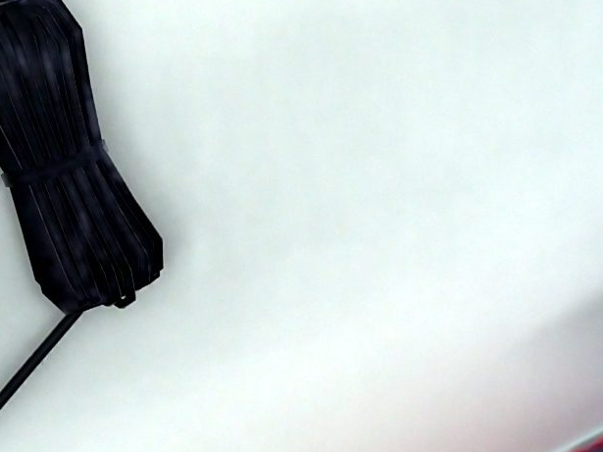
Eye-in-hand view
So how far is the point at (421, 229) from the black cord at (30, 117)? A rough figure will do.

0.12 m

Looking at this photo, what's the depth of the black cord at (30, 117)? A rough figure will do.

0.19 m

Which sits in front relative to the camera, the point at (432, 433) or the point at (9, 243)?

the point at (9, 243)

Tell me the distance between the camera and the point at (289, 260). A rough figure will do.

0.24 m

What is the Euclidean distance between the point at (289, 260) and the point at (196, 330)? A rough figure will do.

0.03 m

